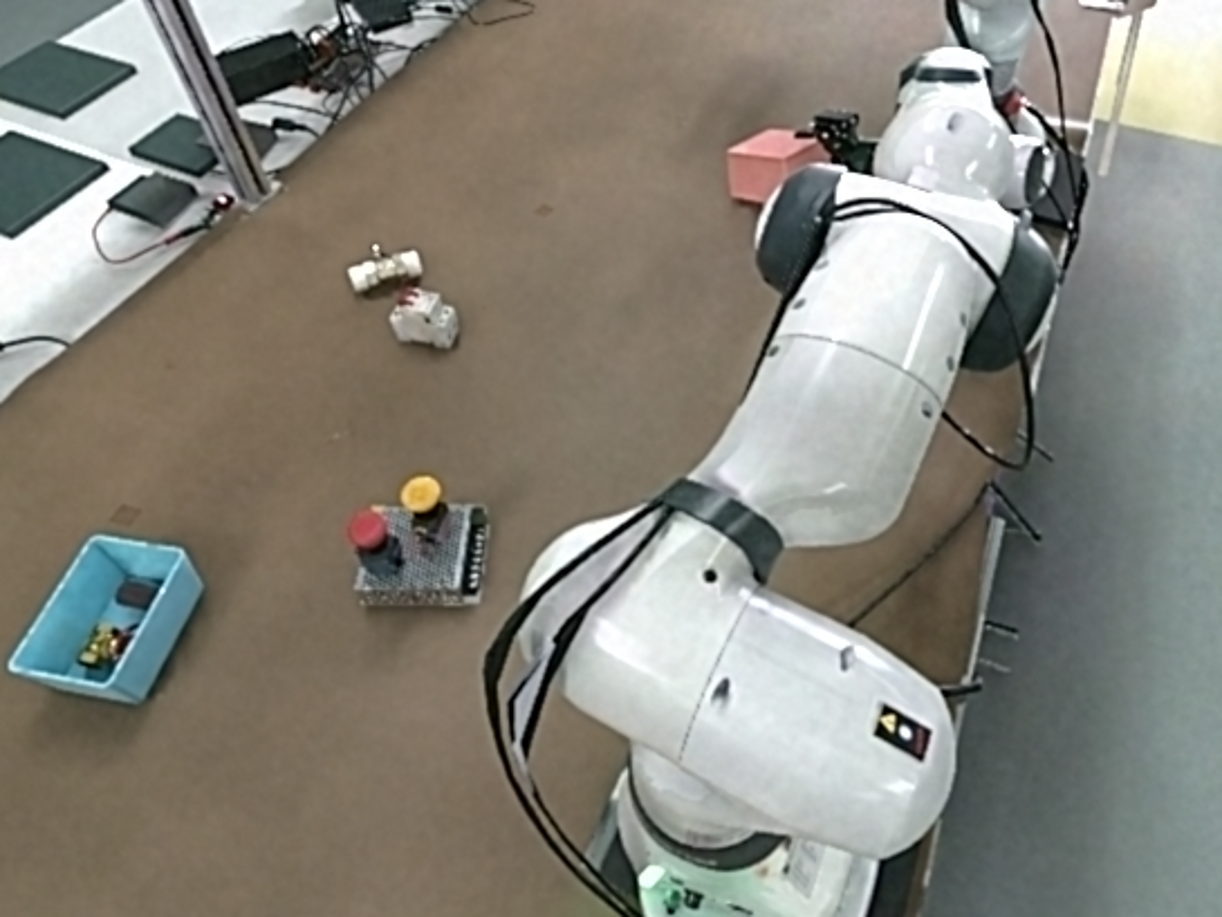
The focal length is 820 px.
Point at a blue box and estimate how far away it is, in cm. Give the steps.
Location: (149, 651)
Opposite edges: (58, 589), (170, 650)
Span in pixels = √((170 − 58)² + (650 − 589)²) = 128 px
Real span ≈ 12.3 cm
Distance from the camera = focal length × real span ÷ span in pixels = 820 × 12.3 ÷ 128 = 78.8 cm
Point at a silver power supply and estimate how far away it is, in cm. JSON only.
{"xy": [467, 541], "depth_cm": 89.2}
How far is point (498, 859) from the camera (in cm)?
72.8
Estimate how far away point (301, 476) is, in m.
0.99
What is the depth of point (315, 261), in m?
1.23
